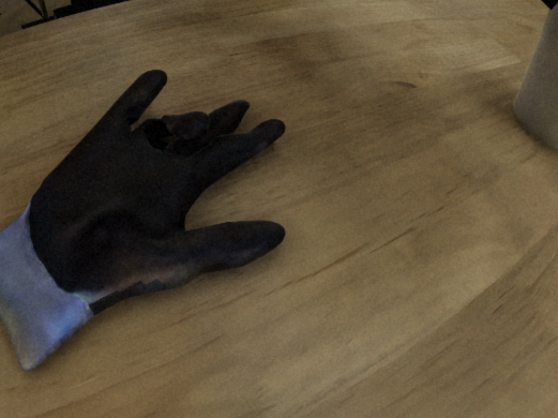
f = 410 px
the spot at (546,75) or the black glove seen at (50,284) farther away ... spot at (546,75)
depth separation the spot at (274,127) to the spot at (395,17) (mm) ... 184
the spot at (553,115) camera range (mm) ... 289
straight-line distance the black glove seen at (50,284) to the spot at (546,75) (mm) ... 369
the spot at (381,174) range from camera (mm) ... 247
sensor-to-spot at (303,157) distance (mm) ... 245
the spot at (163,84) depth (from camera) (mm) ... 227
